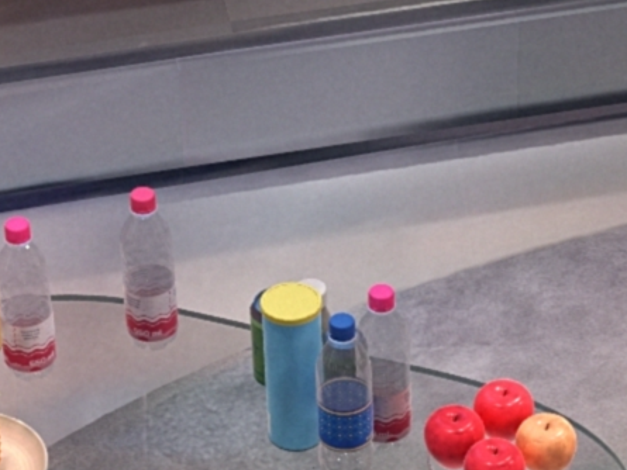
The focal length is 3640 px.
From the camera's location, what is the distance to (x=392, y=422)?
4.232m

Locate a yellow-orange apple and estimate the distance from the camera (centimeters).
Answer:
(553, 448), 416.6 centimeters

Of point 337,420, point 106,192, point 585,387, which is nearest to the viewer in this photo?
point 337,420

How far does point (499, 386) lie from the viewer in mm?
4245

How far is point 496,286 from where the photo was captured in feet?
16.921

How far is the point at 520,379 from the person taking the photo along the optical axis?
4986mm

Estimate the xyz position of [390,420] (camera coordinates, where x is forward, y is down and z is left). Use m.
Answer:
(4.229, 0.215, -0.090)

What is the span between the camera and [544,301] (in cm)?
512.5

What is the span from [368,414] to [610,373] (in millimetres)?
890

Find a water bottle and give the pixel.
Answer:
(13, 293)

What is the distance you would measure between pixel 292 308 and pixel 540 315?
39.03 inches

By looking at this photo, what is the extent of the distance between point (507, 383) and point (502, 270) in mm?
948

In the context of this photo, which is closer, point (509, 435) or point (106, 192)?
point (509, 435)

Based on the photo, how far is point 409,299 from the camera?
514.0 centimetres

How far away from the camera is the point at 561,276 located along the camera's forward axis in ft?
16.966

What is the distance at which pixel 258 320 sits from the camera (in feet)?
14.130

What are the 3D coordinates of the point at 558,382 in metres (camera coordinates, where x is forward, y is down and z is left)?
(4.978, 0.201, -0.335)

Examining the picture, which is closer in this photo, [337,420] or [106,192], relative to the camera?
[337,420]

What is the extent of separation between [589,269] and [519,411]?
3.238 feet
